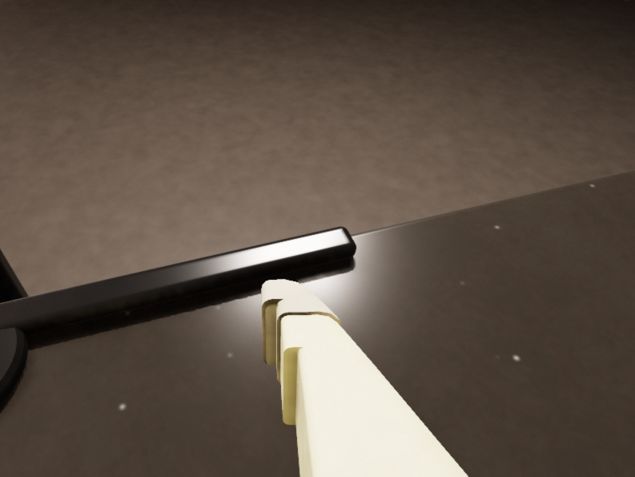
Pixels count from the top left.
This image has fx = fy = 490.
In which direction and by how much should the end effector translate sideways to align with point column 245, row 272? [inches]
Answer:
0.4 inches right.
Distance between end-effector fingertips and point column 334, row 289? [inches]
Answer:
3.4 inches.
Determine whether the gripper is lined up with point column 632, row 476 to a tolerance of 2 inches. True or false?
Answer:
False.
remaining gripper advance to point column 245, row 272? [inches]
Answer:
2.4 inches.
